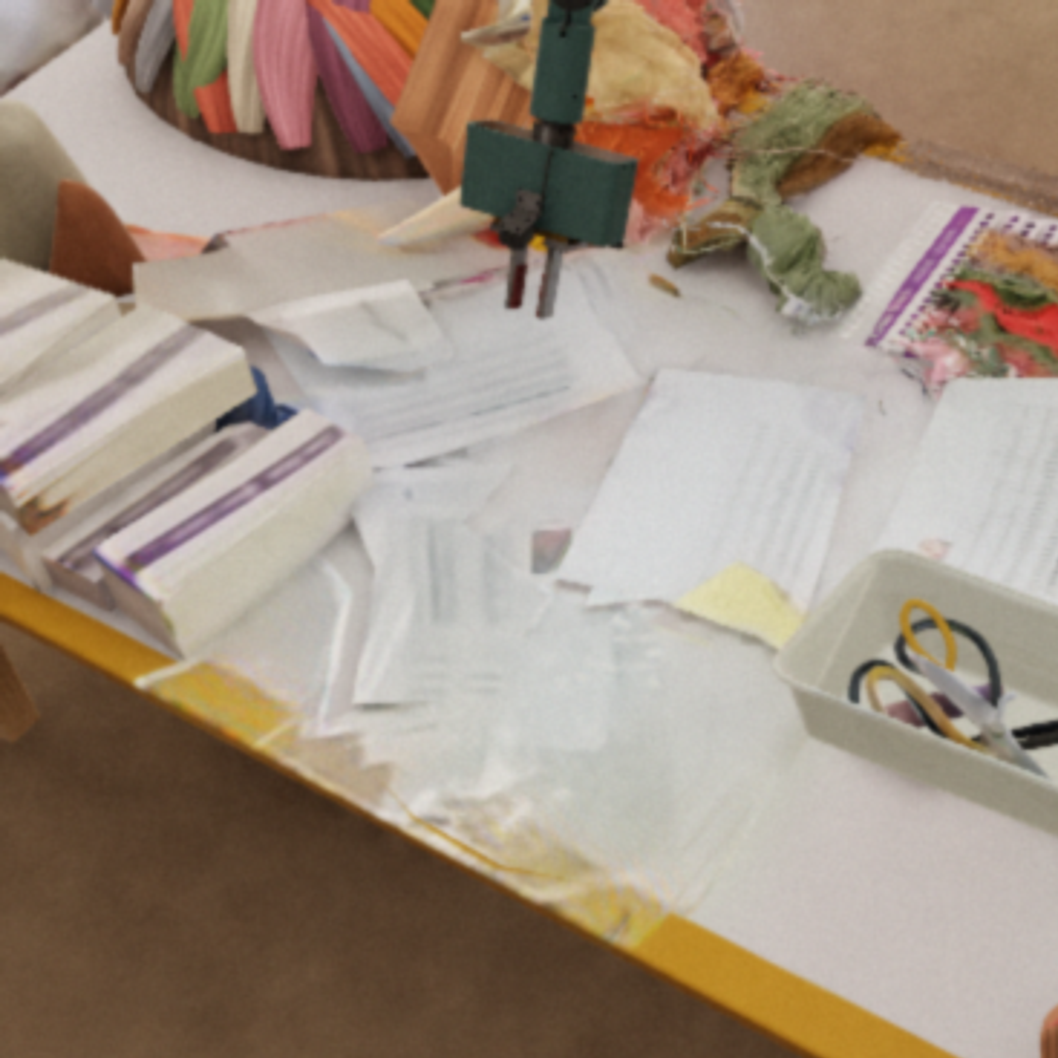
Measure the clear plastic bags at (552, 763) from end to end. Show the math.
True span ~ 26.0 cm
Opposite edges: (421, 820), (709, 697)
Apparent span = sqrt((709 - 421)**2 + (820 - 697)**2) = 313 px
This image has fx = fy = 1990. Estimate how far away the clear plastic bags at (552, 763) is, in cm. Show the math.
Distance from the camera = focal length * true span / apparent span = 1990 * 26.0 / 313 = 165.3 cm
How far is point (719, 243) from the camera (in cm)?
202.5
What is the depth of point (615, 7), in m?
1.990
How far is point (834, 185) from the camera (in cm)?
214.5
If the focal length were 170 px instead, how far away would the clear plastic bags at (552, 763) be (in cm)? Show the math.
Distance from the camera = focal length * true span / apparent span = 170 * 26.0 / 313 = 14.1 cm
